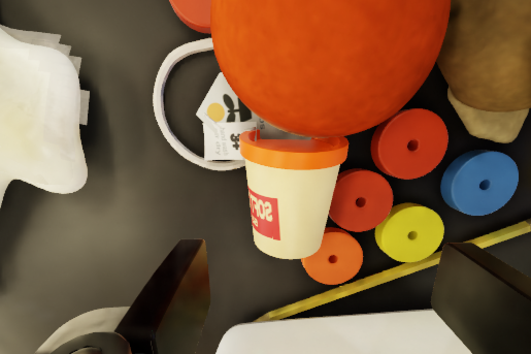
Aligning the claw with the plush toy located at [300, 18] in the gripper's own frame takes 0.7 centimetres left and 6.5 centimetres up.
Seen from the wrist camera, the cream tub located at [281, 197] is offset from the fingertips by 1.0 centimetres left.
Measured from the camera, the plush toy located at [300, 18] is 7.5 centimetres away.
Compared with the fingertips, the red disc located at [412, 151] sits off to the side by 5.9 centimetres right.
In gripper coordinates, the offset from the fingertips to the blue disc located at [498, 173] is 10.7 centimetres right, 1.1 centimetres up and 7.3 centimetres forward.
